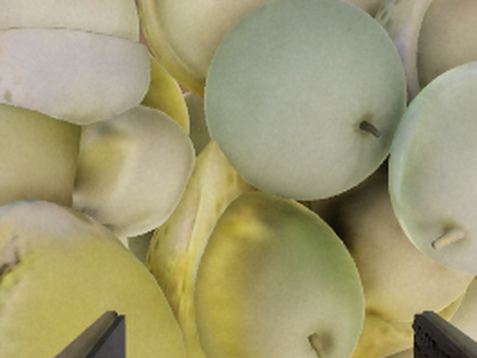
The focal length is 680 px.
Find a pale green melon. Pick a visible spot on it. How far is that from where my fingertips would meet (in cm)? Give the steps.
Where the fingertips would meet: pixel (269, 354), depth ~ 20.2 cm
Pale green melon: pixel (320, 91), depth ~ 29.9 cm
Forward = object depth - fingertip depth = 29.9 - 20.2 = 9.7 cm
Right of the fingertips ~ 2.5 cm
Down from the fingertips ~ -9.2 cm
Distance = sqrt(forward**2 + right**2 + down**2) = sqrt(9.7**2 + 2.5**2 + (-9.2)**2) = 13.6 cm
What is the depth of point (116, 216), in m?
0.32
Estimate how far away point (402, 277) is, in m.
0.36
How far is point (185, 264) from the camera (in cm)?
31.8
